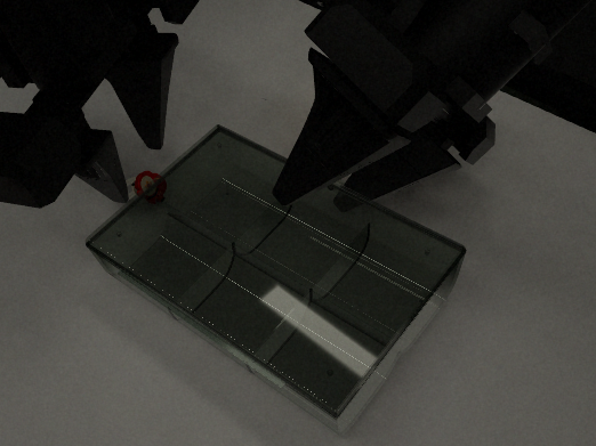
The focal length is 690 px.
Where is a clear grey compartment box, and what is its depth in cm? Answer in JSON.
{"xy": [331, 269], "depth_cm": 37.0}
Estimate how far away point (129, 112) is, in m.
0.457
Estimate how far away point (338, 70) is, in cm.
31.2
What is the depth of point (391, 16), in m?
0.350
